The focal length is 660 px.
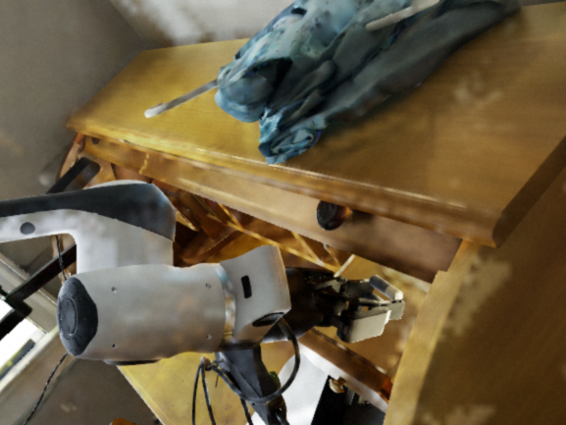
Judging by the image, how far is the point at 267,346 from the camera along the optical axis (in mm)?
1198

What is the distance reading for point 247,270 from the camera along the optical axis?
605 mm

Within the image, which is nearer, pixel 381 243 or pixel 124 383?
pixel 381 243

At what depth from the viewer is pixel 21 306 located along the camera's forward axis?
4.425 feet

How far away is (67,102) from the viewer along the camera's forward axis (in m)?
1.587

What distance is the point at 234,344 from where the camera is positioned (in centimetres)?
62.2

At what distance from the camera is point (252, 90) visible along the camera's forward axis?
2.033 ft

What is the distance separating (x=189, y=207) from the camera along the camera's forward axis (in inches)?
52.76

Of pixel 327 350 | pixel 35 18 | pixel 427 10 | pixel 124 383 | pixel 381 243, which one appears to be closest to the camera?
pixel 381 243

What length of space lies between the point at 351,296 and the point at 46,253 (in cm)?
112.7

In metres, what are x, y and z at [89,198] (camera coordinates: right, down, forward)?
(-0.186, -0.012, 0.646)

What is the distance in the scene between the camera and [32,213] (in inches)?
24.88

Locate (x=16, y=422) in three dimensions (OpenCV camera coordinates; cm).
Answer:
(-66.8, 52.8, 164.4)

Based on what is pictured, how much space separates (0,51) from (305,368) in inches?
38.87

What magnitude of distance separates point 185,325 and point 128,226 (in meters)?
0.125

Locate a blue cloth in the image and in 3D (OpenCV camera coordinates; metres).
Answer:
(311,74), at (0.026, -0.125, 0.610)

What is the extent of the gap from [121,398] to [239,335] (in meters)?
1.289

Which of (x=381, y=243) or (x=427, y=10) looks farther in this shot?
(x=427, y=10)
